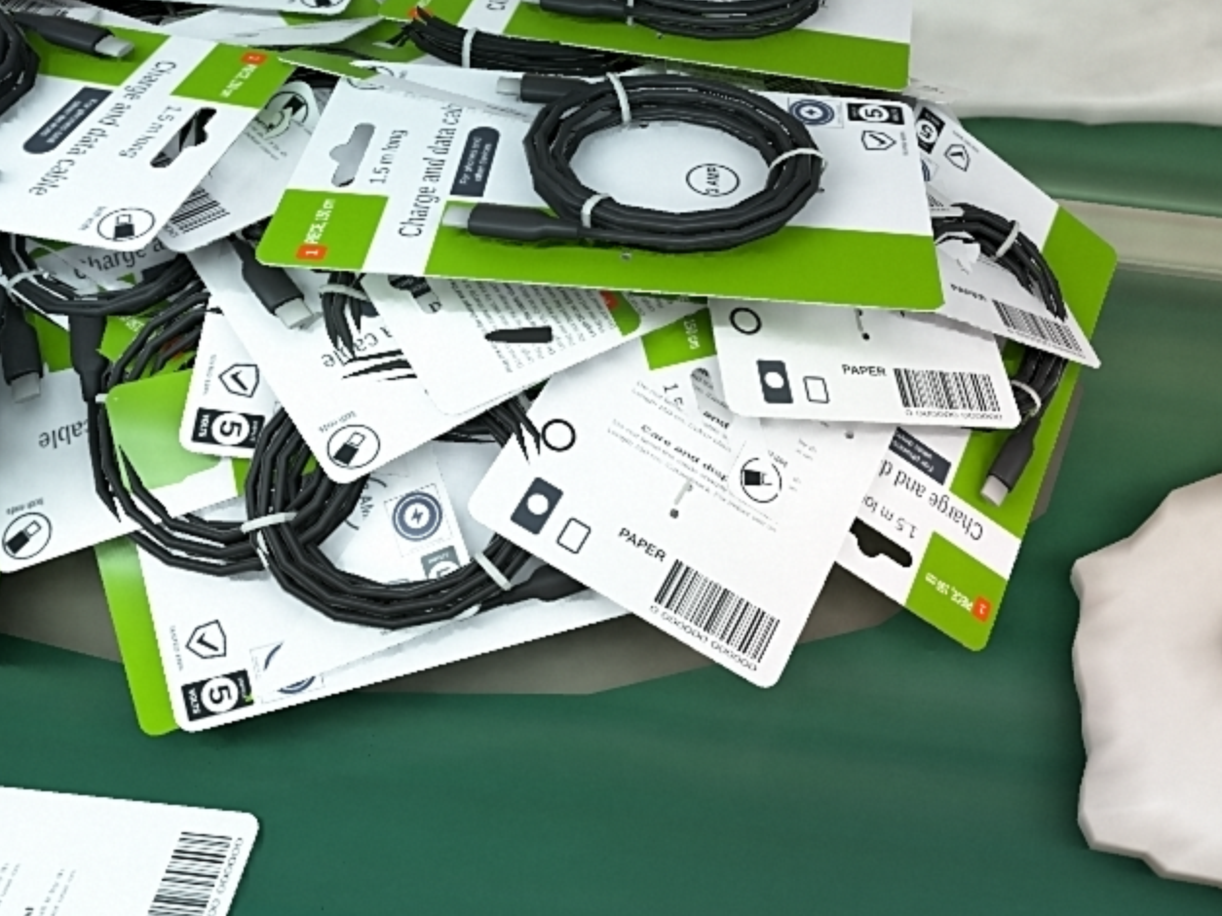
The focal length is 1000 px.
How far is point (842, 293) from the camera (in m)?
0.26
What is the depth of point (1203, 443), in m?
0.40
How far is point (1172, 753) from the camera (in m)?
0.29
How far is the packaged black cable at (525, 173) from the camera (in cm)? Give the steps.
Actual size ≈ 18.0 cm
Edges: (300, 157), (927, 202)
Apparent size = sqrt((927 - 300)^2 + (202 - 157)^2) = 629 px
Distance from the camera = focal length * actual size / apparent size = 1000 * 18.0 / 629 = 28.6 cm
